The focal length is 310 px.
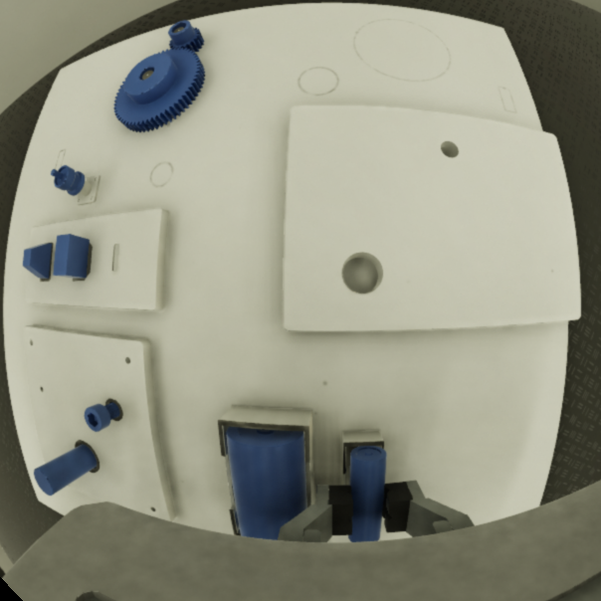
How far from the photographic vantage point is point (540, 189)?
11.2 cm

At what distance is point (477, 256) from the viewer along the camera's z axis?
0.116 meters

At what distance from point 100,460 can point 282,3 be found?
329mm

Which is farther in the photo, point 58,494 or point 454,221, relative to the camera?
point 58,494

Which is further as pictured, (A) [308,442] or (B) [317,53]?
(B) [317,53]

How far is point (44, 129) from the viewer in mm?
161

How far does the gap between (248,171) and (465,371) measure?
14.4 cm

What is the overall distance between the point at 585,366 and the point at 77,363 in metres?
0.301

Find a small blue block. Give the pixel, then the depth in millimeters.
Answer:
[42, 253], 137 millimeters

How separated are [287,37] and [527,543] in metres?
0.260

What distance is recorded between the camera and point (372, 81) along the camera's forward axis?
135mm

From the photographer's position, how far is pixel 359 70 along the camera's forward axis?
13.6 centimetres

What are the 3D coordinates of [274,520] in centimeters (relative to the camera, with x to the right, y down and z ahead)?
(-1.3, 9.2, 10.5)

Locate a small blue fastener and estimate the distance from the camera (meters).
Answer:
[97,419], 0.119 meters

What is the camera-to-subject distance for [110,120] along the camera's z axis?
0.499 ft

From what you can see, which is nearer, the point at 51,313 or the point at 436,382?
the point at 436,382

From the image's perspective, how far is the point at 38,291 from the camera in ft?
0.479

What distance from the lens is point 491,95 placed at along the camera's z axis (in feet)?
0.419

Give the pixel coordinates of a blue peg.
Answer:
[57, 471]

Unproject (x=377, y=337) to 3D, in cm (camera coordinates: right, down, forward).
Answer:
(3.4, 1.7, 13.4)
